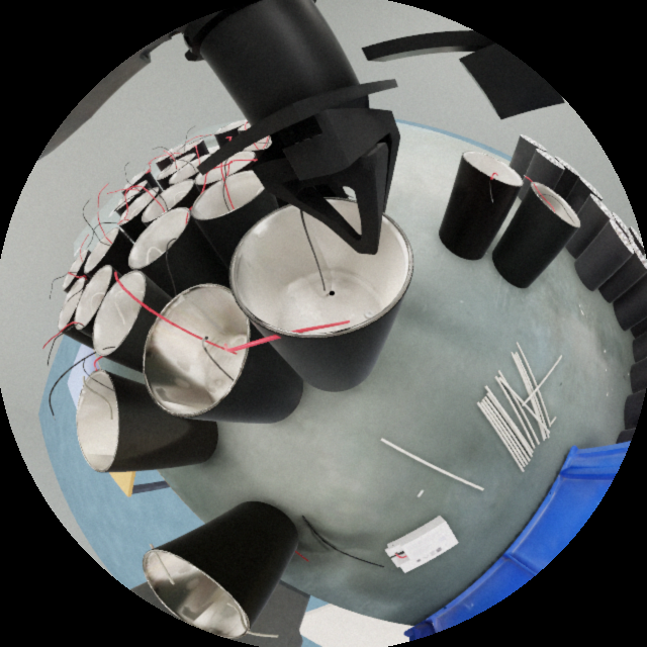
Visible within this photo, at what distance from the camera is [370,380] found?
261mm

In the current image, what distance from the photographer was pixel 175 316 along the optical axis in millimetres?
159

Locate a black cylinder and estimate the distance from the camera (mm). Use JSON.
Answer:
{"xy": [153, 434], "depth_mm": 143}

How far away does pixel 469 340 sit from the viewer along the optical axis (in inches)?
10.36

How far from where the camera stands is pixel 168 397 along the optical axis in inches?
5.26

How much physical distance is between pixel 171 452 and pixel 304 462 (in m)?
0.148

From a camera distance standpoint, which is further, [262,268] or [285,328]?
[285,328]

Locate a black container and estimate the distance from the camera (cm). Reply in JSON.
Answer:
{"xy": [280, 255], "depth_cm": 15.7}

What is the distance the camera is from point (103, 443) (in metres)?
0.133

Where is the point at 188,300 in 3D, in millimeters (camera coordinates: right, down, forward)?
(-107, -18, 158)

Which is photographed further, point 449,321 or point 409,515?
point 449,321

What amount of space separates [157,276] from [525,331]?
495 millimetres

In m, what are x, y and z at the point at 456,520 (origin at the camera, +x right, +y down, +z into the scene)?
(0.162, 0.240, 0.168)

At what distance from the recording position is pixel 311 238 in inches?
6.22

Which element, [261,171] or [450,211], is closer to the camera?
[261,171]

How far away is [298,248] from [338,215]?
0.046m

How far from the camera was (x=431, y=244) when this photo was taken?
13.26 inches

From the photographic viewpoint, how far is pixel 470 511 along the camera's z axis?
0.169m

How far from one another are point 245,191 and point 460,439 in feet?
1.352
